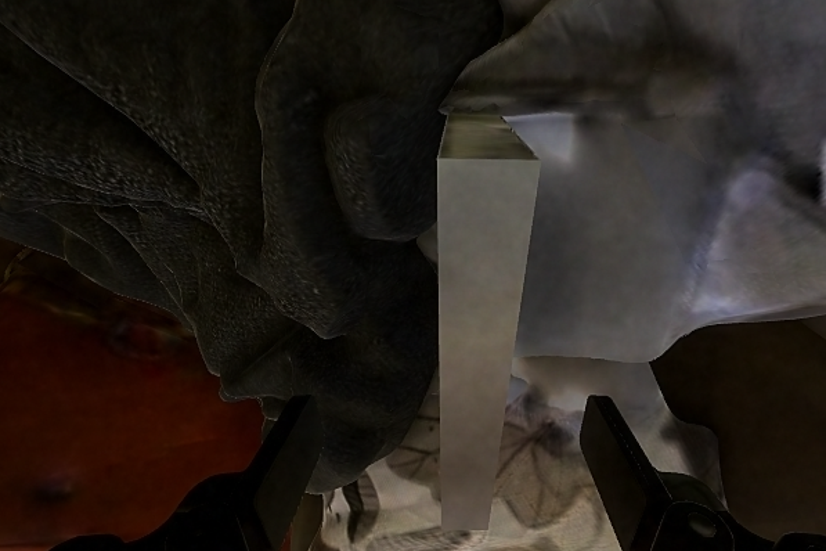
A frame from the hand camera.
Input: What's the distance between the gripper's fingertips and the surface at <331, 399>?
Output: 0.150 m.
